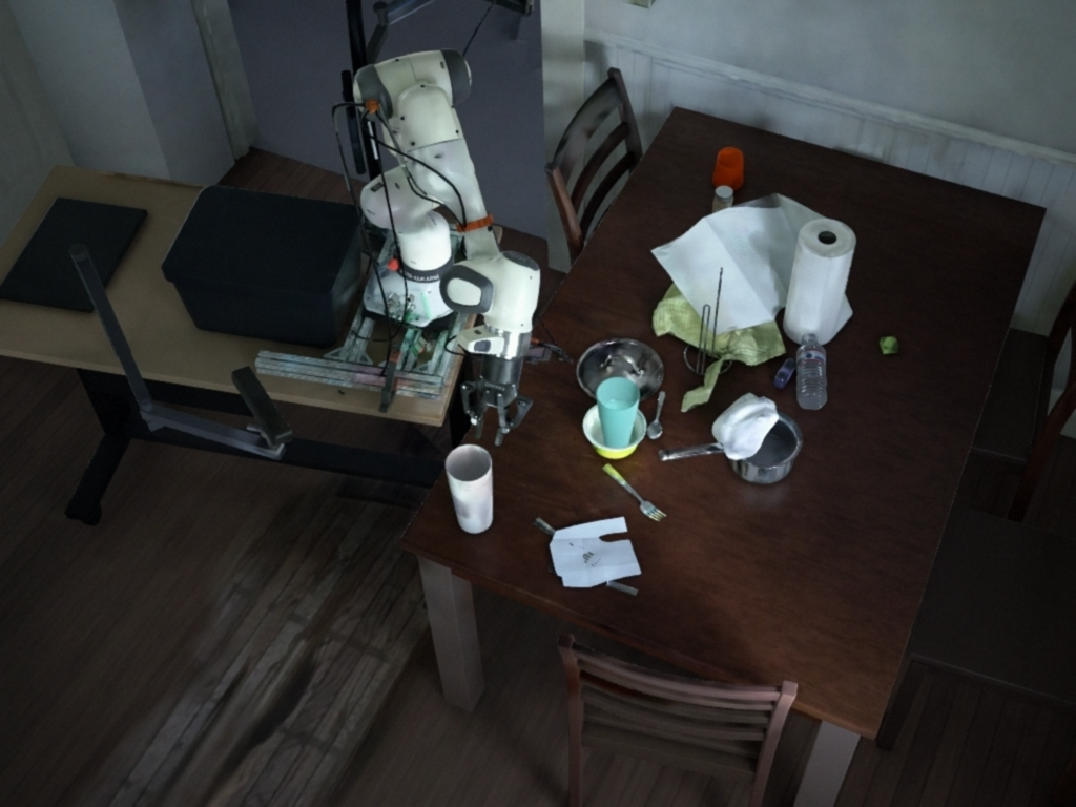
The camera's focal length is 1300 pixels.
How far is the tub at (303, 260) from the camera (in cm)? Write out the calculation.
Actual size ≈ 43.5 cm
Opposite edges: (167, 252), (361, 280)
Size in pixels = √((361 − 167)² + (280 − 252)²) = 196 px
Distance from the camera = focal length × actual size ÷ size in pixels = 1300 × 43.5 ÷ 196 = 288.5 cm
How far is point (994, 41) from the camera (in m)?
2.92
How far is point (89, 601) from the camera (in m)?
3.44
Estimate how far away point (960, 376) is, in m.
2.85
